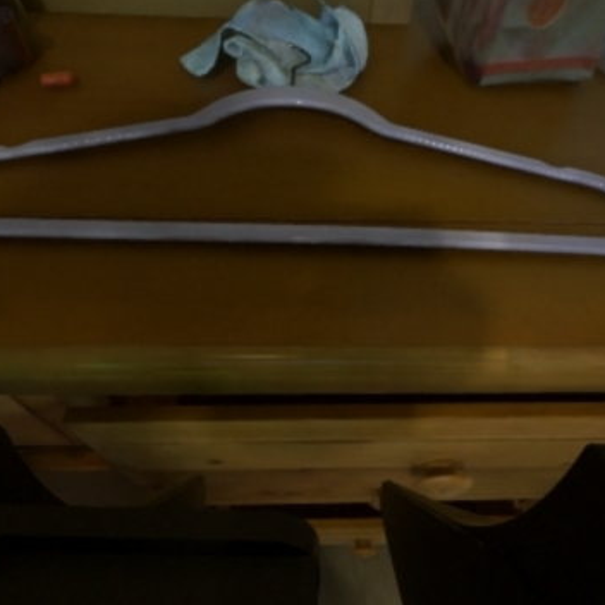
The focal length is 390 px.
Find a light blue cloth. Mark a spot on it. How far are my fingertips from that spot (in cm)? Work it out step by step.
Where the fingertips would meet: pixel (293, 487), depth ≈ 14.9 cm
Light blue cloth: pixel (337, 61), depth ≈ 32.0 cm
Forward = object depth - fingertip depth = 32.0 - 14.9 = 17.1 cm
Right of the fingertips ≈ 2.8 cm
Down from the fingertips ≈ -25.7 cm
Distance = sqrt(forward^2 + right^2 + down^2) = sqrt(17.1^2 + 2.8^2 + (-25.7)^2) = 31.0 cm
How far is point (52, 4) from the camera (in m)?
0.39
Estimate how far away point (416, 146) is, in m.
0.27
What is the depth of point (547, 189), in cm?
24.3
